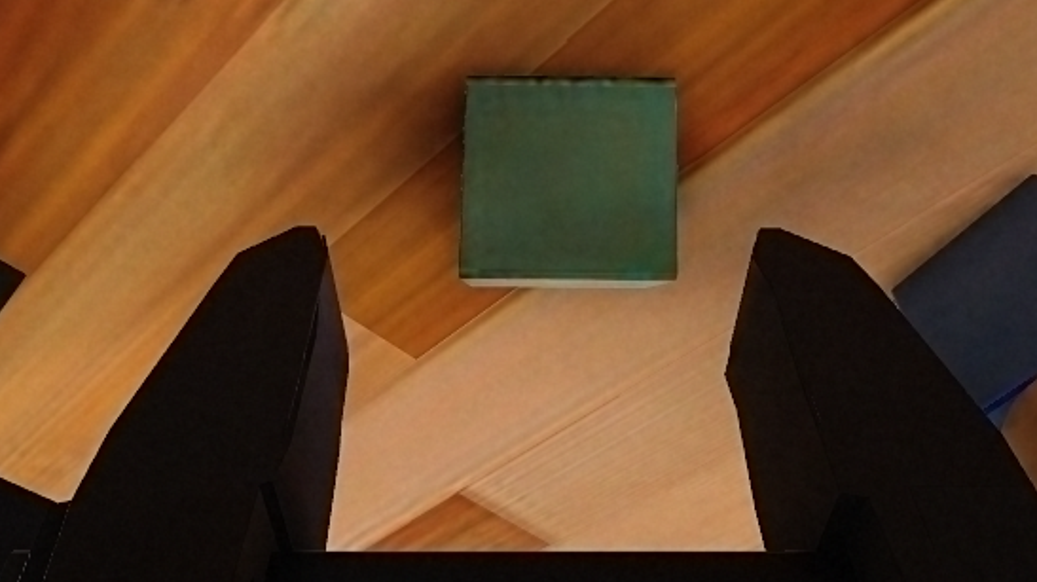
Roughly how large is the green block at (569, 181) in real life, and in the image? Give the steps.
Actual size ≈ 2.9 cm
Edges: (462, 180), (676, 182)
Apparent size = √((676 − 462)² + (182 − 180)²) = 214 px
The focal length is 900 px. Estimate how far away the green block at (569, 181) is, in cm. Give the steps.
Depth = focal length × actual size ÷ apparent size = 900 × 2.9 ÷ 214 = 12.2 cm
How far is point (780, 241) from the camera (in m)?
0.108
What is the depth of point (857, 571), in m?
0.080
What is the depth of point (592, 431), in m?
0.174
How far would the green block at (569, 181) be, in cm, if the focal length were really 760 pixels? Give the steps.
Depth = focal length × actual size ÷ apparent size = 760 × 2.9 ÷ 214 = 10.3 cm
